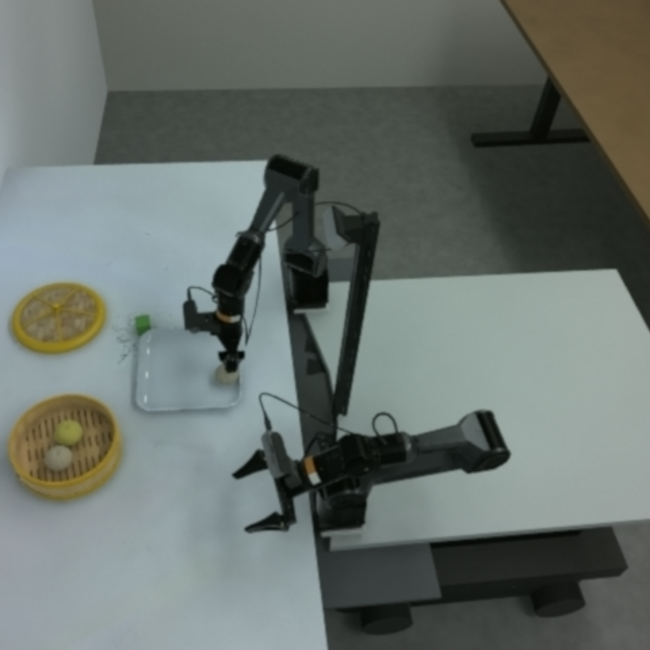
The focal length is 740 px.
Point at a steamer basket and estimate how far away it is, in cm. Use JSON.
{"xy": [91, 477], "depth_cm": 142.2}
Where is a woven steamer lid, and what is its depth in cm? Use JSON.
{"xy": [46, 325], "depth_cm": 168.7}
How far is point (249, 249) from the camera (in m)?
1.432
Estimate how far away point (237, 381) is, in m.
1.630
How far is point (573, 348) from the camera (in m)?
1.809
